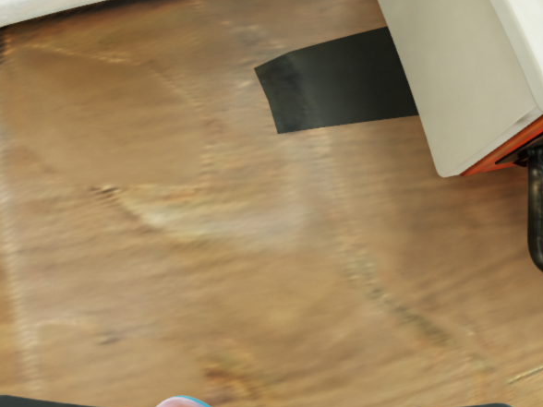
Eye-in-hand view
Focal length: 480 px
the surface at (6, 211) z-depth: 20.1cm
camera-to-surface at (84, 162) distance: 21.0cm
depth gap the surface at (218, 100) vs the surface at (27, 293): 3.0cm
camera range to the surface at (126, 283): 19.9cm
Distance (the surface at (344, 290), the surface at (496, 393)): 9.2cm
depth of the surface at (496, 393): 19.9cm
